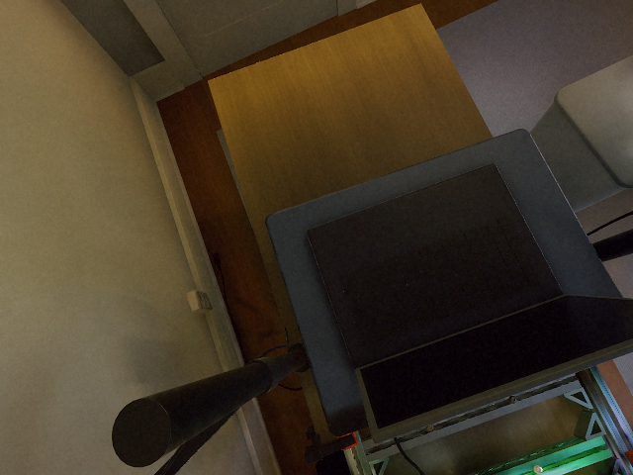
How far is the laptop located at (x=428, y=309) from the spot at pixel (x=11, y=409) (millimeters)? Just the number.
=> 640
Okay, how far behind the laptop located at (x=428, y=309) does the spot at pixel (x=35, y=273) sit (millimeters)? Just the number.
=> 100
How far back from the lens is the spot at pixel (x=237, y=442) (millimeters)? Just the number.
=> 1183
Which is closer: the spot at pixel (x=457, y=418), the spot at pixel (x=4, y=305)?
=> spot at pixel (x=4, y=305)
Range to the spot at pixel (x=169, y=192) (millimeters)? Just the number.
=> 1530
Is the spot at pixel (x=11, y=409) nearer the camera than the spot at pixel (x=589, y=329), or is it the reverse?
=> spot at pixel (x=589, y=329)
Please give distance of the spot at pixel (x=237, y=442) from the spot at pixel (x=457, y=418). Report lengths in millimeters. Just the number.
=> 803
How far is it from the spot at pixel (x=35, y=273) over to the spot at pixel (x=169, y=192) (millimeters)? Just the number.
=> 906
